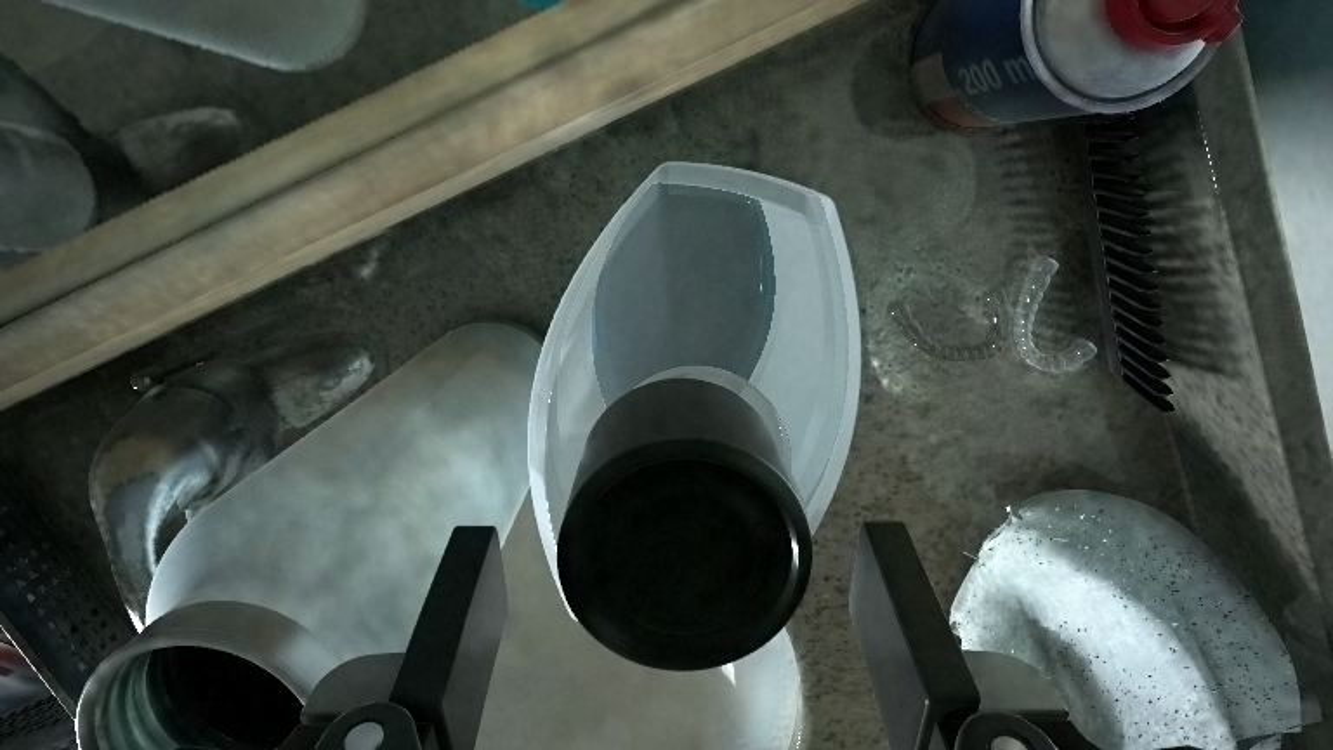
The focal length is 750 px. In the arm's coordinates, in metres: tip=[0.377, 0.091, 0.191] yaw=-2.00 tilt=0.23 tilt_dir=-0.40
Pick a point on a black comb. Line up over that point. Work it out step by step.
Black comb: at (1118, 309)
Spot straight below the gripper: (675, 325)
Error right in the picture: about 0.202 m
Error up in the picture: about 0.007 m
Picture right, in the arm's axes = (cos(yaw), sin(yaw)) = (cos(-2.00), sin(-2.00)) = (-0.416, -0.909)
Picture up, in the arm's axes = (-sin(yaw), cos(yaw)) = (0.909, -0.416)
Move = error right * picture right + error up * picture up = 0.202 * (-0.416, -0.909) + 0.007 * (0.909, -0.416) = (-0.078, -0.187) m
New position = tip + move = (0.377, 0.091) + (-0.078, -0.187) = (0.299, -0.096) m
Distance to move = sqrt((-0.078)^2 + (-0.187)^2) = 0.203 m
Lined up to begin with (within 0.02 m)? 0.203 >= 0.02, so no
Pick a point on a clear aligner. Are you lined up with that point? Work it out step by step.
Clear aligner: at (1035, 280)
Spot straight below the gripper: (675, 325)
Error right in the picture: about 0.173 m
Error up in the picture: about 0.018 m
Picture right, in the arm's axes = (cos(yaw), sin(yaw)) = (cos(-2.00), sin(-2.00)) = (-0.416, -0.909)
Picture up, in the arm's axes = (-sin(yaw), cos(yaw)) = (0.909, -0.416)
Move = error right * picture right + error up * picture up = 0.173 * (-0.416, -0.909) + 0.018 * (0.909, -0.416) = (-0.056, -0.165) m
New position = tip + move = (0.377, 0.091) + (-0.056, -0.165) = (0.321, -0.074) m
Distance to move = sqrt((-0.056)^2 + (-0.165)^2) = 0.174 m
Lined up (within 0.02 m)? 0.174 >= 0.02, so no
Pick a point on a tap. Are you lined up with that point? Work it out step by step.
Tap: at (141, 450)
Spot straight below the gripper: (675, 325)
Error right in the picture: about -0.214 m
Error up in the picture: about -0.042 m
Picture right, in the arm's axes = (cos(yaw), sin(yaw)) = (cos(-2.00), sin(-2.00)) = (-0.416, -0.909)
Picture up, in the arm's axes = (-sin(yaw), cos(yaw)) = (0.909, -0.416)
Move = error right * picture right + error up * picture up = -0.214 * (-0.416, -0.909) + (-0.042) * (0.909, -0.416) = (0.051, 0.212) m
New position = tip + move = (0.377, 0.091) + (0.051, 0.212) = (0.428, 0.303) m
Distance to move = sqrt(0.051^2 + 0.212^2) = 0.218 m
Lined up (within 0.02 m)? 0.218 >= 0.02, so no
